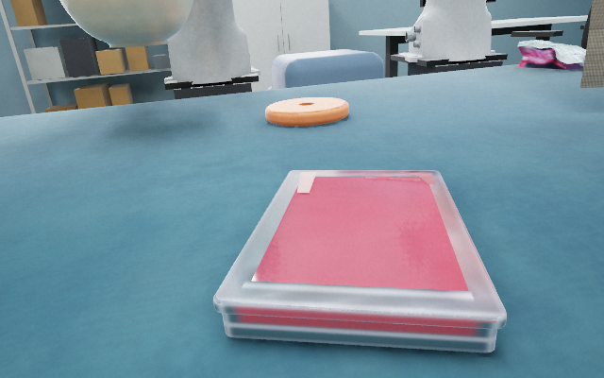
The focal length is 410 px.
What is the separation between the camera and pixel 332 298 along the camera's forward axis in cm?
12.4

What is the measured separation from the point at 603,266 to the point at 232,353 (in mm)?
139

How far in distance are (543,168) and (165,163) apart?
0.260 m

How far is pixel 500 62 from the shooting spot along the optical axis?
32.35 inches

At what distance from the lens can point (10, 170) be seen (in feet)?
1.077

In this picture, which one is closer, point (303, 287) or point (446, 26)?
point (303, 287)

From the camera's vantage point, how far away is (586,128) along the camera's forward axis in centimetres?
32.7

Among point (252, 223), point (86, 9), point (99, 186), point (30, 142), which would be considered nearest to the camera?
point (252, 223)

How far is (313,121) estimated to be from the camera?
39.4 cm

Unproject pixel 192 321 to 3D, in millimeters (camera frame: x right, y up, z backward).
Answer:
(-38, -46, -142)

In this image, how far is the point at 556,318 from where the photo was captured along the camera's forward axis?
131 millimetres

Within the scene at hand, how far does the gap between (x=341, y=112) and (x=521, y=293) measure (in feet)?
0.943

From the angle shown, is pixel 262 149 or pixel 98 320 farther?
pixel 262 149

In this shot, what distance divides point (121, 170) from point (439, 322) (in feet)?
0.868

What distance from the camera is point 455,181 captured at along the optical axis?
0.798 ft

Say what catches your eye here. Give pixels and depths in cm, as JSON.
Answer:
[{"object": "orange disc", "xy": [330, 110], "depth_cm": 39.8}]

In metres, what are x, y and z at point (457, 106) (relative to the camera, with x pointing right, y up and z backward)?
(0.165, 0.088, -0.439)

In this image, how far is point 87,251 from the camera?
194 millimetres
